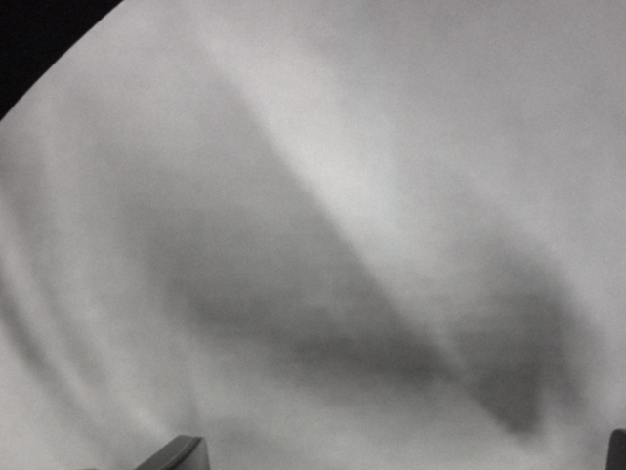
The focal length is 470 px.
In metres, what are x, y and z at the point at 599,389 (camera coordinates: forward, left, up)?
(0.107, -0.078, -0.043)

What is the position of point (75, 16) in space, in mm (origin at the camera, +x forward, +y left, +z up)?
(876, 540, 477)

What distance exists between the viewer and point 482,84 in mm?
107

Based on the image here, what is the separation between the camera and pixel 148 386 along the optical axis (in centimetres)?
11.5

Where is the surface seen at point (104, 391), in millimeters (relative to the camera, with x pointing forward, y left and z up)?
(116, 58, -42)

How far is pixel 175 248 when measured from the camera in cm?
11.3

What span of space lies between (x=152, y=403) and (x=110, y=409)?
14 millimetres

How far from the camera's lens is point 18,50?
0.888 meters

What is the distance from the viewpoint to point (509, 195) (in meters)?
0.108

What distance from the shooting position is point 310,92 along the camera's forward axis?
0.361 ft

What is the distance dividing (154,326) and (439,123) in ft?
0.287

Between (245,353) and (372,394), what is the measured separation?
3.3cm

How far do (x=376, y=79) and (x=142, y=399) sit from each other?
0.102 meters

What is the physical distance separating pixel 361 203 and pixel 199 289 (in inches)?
1.77

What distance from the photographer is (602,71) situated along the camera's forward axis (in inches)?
4.12

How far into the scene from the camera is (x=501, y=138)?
0.352 feet

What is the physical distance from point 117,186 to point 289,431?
76 mm

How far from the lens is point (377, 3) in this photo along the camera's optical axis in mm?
108
